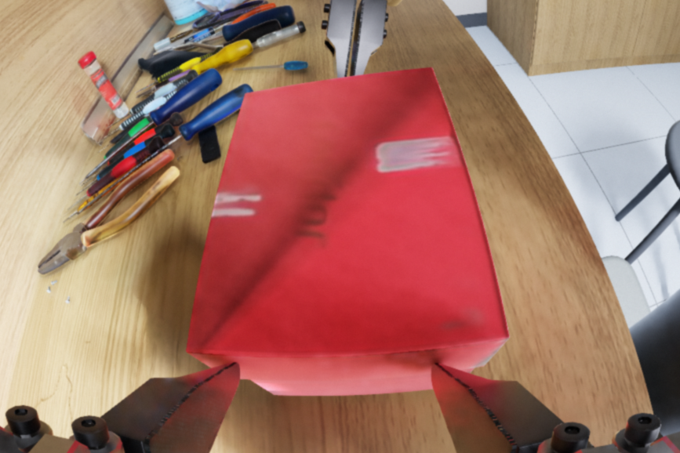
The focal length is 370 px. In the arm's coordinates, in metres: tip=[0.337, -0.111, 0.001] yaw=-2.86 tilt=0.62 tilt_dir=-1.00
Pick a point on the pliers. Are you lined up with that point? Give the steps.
Pliers: at (74, 244)
Where the gripper would land, going straight down: (369, 398)
Gap right in the picture ≈ -0.254 m
Gap up in the picture ≈ 0.104 m
Picture right, in the arm's axes = (cos(yaw), sin(yaw)) = (cos(-2.86), sin(-2.86)) = (-0.961, -0.278)
Picture up, in the arm's axes = (-sin(yaw), cos(yaw)) = (0.278, -0.961)
Move = gap right × picture right + gap up × picture up = -0.254 × (-0.961, -0.278) + 0.104 × (0.278, -0.961) = (0.273, -0.029) m
Target = tip + move = (0.337, -0.111) + (0.273, -0.029) = (0.610, -0.140) m
Distance to move = √(0.273² + (-0.029)²) = 0.275 m
Lined up (within 0.02 m)? 0.275 ≥ 0.02, so no
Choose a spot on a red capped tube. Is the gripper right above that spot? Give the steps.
Red capped tube: at (103, 87)
Where the gripper would land, going straight down: (369, 398)
Gap right in the picture ≈ -0.299 m
Gap up in the picture ≈ 0.301 m
Picture right, in the arm's axes = (cos(yaw), sin(yaw)) = (cos(-2.86), sin(-2.86)) = (-0.961, -0.278)
Picture up, in the arm's axes = (-sin(yaw), cos(yaw)) = (0.278, -0.961)
Move = gap right × picture right + gap up × picture up = -0.299 × (-0.961, -0.278) + 0.301 × (0.278, -0.961) = (0.371, -0.206) m
Target = tip + move = (0.337, -0.111) + (0.371, -0.206) = (0.708, -0.317) m
Distance to move = √(0.371² + (-0.206)²) = 0.424 m
Lined up (within 0.02 m)? 0.424 ≥ 0.02, so no
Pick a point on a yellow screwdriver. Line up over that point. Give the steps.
Yellow screwdriver: at (243, 51)
Where the gripper would land, going straight down: (369, 398)
Gap right in the picture ≈ -0.133 m
Gap up in the picture ≈ 0.358 m
Picture right, in the arm's axes = (cos(yaw), sin(yaw)) = (cos(-2.86), sin(-2.86)) = (-0.961, -0.278)
Picture up, in the arm's axes = (-sin(yaw), cos(yaw)) = (0.278, -0.961)
Move = gap right × picture right + gap up × picture up = -0.133 × (-0.961, -0.278) + 0.358 × (0.278, -0.961) = (0.227, -0.307) m
Target = tip + move = (0.337, -0.111) + (0.227, -0.307) = (0.564, -0.418) m
Distance to move = √(0.227² + (-0.307)²) = 0.382 m
Lined up to begin with (within 0.02 m)? 0.382 ≥ 0.02, so no
